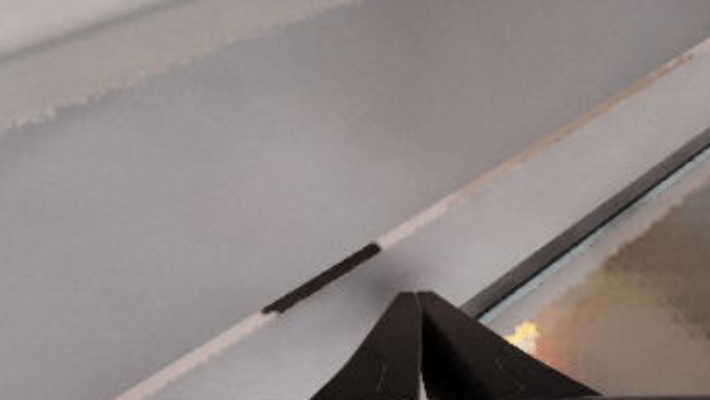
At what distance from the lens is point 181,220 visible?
0.12 m

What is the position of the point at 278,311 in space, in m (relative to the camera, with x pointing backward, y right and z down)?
(-0.089, -0.016, 0.024)

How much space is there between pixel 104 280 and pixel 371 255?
2.55 inches

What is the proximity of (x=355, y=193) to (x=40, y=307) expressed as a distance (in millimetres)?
79

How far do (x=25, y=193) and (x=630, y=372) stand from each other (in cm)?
20.2

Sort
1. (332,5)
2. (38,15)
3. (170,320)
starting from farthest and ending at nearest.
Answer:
(38,15) → (332,5) → (170,320)

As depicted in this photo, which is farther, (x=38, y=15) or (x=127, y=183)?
(x=38, y=15)

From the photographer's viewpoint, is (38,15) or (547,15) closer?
(547,15)

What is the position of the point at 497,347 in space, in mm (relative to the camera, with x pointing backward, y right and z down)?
(-72, 24, 26)

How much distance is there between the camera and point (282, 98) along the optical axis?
17.6 centimetres

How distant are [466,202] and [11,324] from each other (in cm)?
11.0

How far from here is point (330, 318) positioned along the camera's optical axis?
3.90 inches

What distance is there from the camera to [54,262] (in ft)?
0.38

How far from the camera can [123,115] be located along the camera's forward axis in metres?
0.20

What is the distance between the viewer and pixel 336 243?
9.8cm

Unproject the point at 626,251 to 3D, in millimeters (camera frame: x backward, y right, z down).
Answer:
(-151, 95, 19)

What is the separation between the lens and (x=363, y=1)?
0.28 meters

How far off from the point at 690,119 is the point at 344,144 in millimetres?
128

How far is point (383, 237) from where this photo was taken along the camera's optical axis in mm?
97

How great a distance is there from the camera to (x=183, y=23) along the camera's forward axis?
1.093 feet

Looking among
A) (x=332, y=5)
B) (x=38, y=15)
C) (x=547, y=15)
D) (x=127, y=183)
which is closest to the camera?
(x=127, y=183)

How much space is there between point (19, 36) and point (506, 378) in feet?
1.49

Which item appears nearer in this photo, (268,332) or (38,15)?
(268,332)
